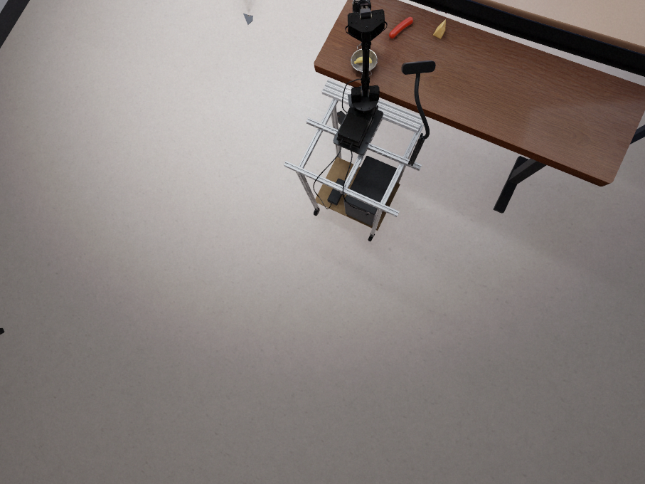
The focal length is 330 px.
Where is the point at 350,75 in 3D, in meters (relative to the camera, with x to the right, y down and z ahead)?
(0.117, -0.679, 1.327)

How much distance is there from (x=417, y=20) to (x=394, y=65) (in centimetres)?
21.4

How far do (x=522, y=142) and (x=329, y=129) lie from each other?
0.719m

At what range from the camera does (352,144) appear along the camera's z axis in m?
1.222

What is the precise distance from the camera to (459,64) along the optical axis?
1.288 metres

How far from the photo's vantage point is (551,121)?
1222 mm

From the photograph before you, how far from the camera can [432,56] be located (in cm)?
130.3

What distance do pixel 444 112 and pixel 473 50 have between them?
0.911 feet

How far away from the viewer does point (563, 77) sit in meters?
1.239

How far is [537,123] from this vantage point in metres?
1.226

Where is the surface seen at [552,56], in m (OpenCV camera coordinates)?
(0.874, -0.709, 1.255)

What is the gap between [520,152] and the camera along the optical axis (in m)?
1.248

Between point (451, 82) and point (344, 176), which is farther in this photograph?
point (344, 176)

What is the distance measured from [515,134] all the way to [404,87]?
45.0 centimetres

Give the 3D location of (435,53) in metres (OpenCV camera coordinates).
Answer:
(0.451, -0.755, 1.304)

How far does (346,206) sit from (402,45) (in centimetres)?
71.8

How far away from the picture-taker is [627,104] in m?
1.203

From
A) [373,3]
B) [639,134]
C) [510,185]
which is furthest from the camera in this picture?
[510,185]

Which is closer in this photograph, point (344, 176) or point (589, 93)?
point (589, 93)

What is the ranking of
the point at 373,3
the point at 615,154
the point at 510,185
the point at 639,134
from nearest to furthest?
the point at 615,154
the point at 373,3
the point at 639,134
the point at 510,185

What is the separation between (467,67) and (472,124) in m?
0.237

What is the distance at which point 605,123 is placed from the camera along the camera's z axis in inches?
47.31

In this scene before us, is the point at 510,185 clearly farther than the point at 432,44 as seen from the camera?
Yes
